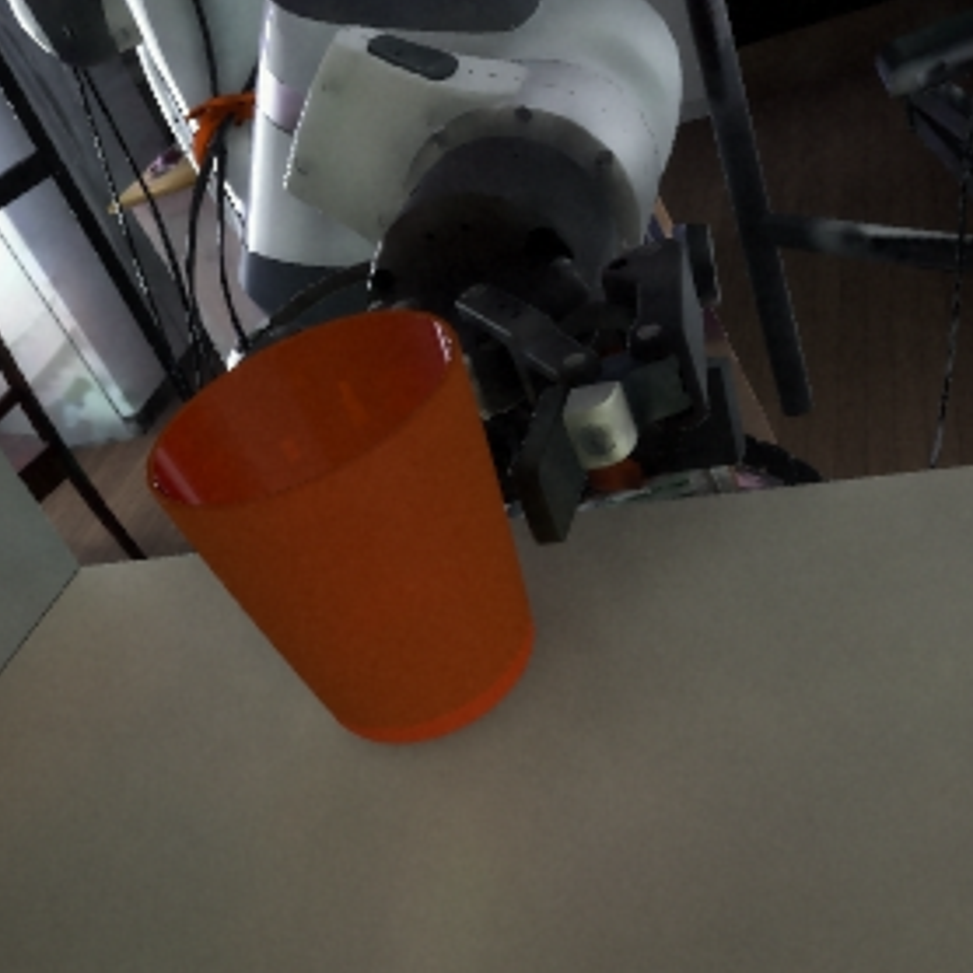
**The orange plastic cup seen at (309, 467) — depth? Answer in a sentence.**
The camera is 299 millimetres from the orange plastic cup seen at (309, 467).

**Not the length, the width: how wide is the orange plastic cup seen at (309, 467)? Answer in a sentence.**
I'd say 65 millimetres.

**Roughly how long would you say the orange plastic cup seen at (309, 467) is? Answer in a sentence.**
It comes to about 103 millimetres.

